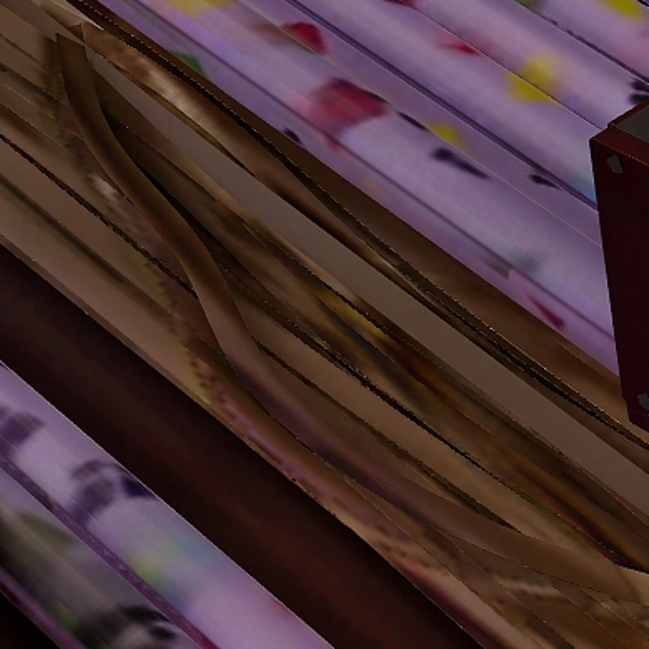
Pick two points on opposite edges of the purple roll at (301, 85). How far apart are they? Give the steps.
Real size ≈ 2.7 cm
Edge pixels: (272, 126), (322, 56)
Size in pixels = √((322 - 272)² + (126 - 56)²) = 86 px
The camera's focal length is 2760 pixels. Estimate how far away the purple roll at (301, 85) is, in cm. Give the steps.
Depth = focal length × real size / size in pixels = 2760 × 2.7 / 86 = 86.7 cm
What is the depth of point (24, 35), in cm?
104.9
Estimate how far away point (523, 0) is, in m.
1.005
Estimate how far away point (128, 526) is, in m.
0.827
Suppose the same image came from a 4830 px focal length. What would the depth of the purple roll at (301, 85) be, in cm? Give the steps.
Depth = focal length × real size / size in pixels = 4830 × 2.7 / 86 = 151.6 cm
